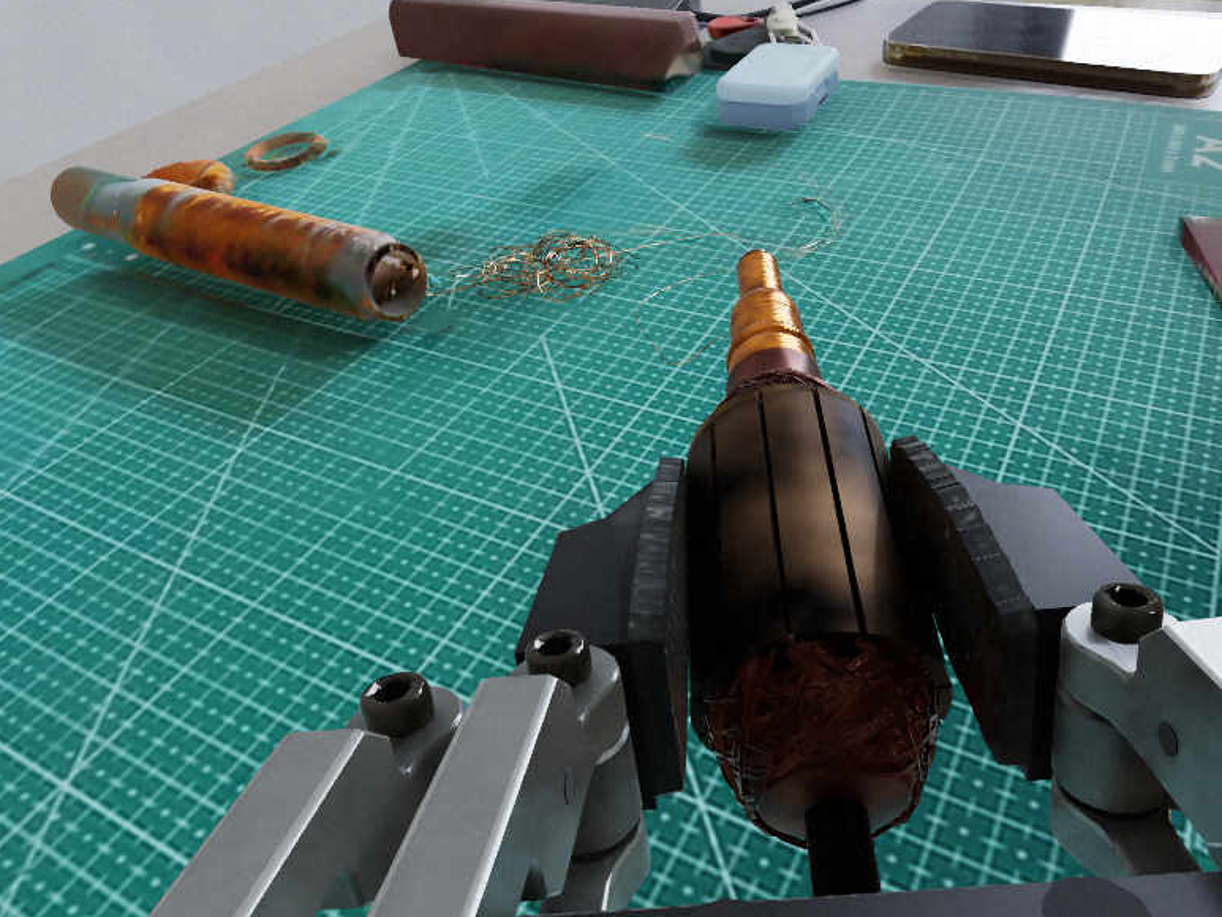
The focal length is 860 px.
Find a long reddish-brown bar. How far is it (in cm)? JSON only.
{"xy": [511, 29], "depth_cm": 46.5}
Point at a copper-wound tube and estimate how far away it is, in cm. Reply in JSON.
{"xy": [157, 217], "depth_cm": 31.4}
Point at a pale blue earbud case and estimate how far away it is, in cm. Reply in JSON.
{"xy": [743, 95], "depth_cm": 38.5}
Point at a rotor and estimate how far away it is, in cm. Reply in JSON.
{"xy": [846, 696], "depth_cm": 9.4}
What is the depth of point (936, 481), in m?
0.105
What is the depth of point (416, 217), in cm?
35.4
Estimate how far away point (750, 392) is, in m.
0.130
